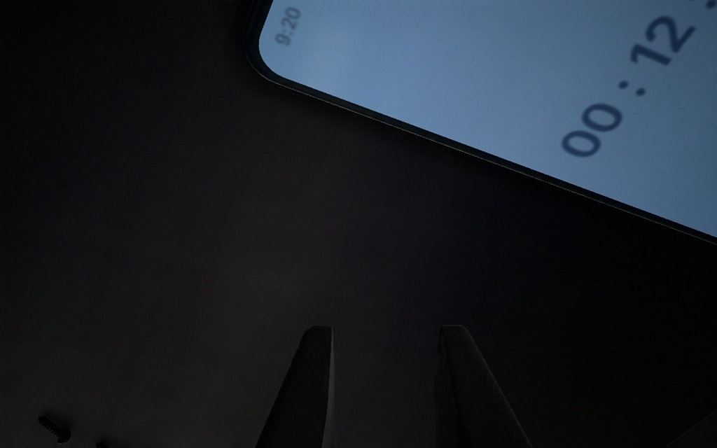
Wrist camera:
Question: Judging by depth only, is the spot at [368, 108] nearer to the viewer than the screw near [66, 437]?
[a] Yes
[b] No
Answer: a

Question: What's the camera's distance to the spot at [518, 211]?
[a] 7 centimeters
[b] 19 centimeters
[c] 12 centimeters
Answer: b

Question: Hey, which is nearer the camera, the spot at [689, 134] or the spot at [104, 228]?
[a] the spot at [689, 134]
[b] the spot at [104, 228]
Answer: a

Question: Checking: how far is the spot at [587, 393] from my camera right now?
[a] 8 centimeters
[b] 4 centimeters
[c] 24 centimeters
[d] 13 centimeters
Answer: c

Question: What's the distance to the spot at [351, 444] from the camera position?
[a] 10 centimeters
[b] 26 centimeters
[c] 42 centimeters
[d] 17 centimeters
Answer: b

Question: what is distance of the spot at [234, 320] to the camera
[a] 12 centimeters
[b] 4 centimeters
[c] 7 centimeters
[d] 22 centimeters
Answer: d

